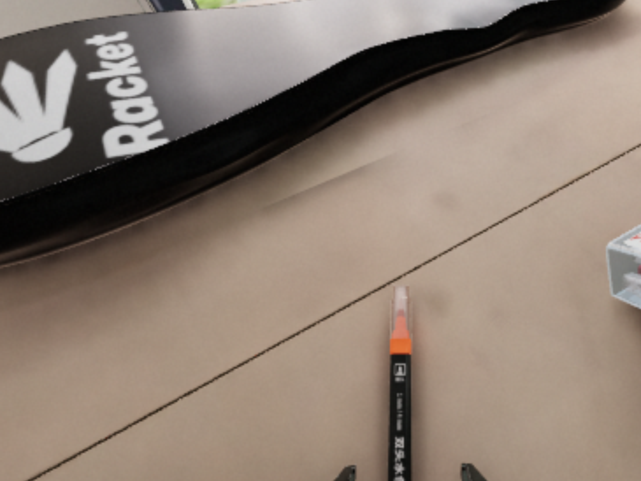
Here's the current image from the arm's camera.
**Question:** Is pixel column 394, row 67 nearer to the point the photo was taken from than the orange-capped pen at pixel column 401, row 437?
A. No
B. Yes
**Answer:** A.

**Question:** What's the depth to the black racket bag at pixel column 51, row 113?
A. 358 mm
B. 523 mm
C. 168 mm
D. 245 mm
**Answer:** D.

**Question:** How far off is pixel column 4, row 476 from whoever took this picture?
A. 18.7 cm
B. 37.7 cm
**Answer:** A.

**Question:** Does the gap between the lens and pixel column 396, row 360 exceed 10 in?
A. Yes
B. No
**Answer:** B.

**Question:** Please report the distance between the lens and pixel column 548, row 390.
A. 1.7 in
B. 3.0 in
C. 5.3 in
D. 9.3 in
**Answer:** C.

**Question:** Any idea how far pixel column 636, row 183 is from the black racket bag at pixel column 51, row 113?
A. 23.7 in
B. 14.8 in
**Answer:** B.

